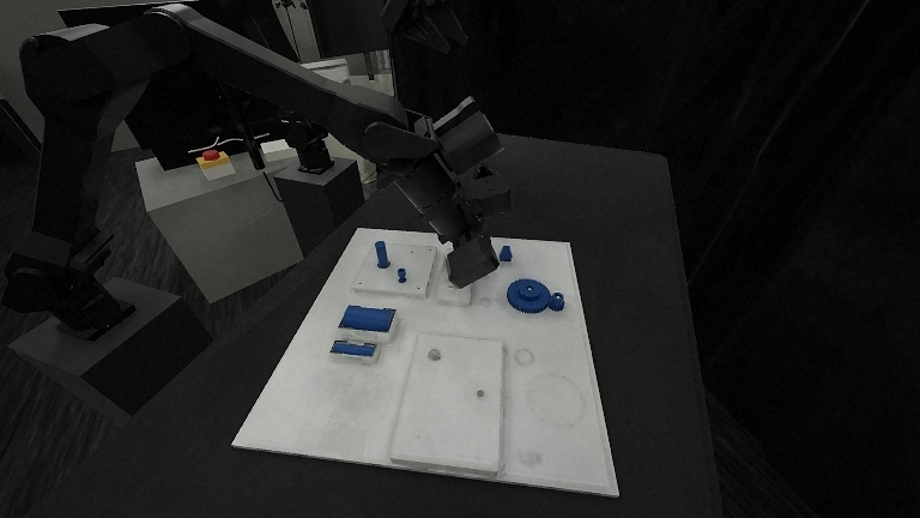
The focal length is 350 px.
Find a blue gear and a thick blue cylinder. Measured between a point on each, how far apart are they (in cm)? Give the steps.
Blue gear: at (539, 295), depth: about 49.4 cm
Thick blue cylinder: at (365, 318), depth: about 44.5 cm
Difference across the image: about 23.4 cm
Depth difference = 49.4 - 44.5 = 4.9 cm
Distance = sqrt(difference across the image^2 + depth difference^2) = sqrt(23.4^2 + 4.9^2) = 23.9 cm
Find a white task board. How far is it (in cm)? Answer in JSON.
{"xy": [508, 383], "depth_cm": 40.9}
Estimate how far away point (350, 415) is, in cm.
38.0
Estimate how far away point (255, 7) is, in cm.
65.5
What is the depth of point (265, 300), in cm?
51.8
